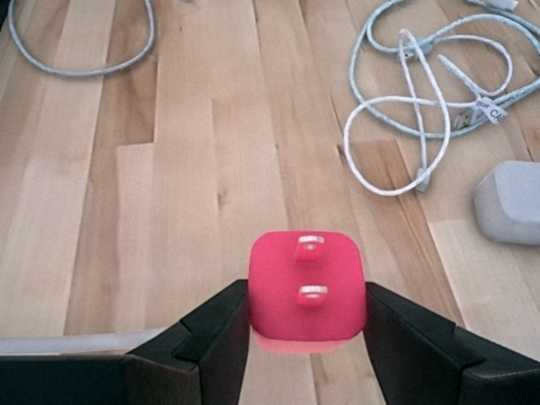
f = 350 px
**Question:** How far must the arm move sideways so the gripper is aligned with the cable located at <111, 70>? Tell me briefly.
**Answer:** Roughly 5.8 inches left for the cable located at <111, 70>.

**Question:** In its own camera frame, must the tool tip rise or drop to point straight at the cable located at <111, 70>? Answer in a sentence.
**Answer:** Head up to aim at the cable located at <111, 70>.

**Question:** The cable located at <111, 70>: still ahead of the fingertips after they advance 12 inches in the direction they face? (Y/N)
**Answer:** N

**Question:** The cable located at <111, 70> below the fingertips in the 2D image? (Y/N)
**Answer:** N.

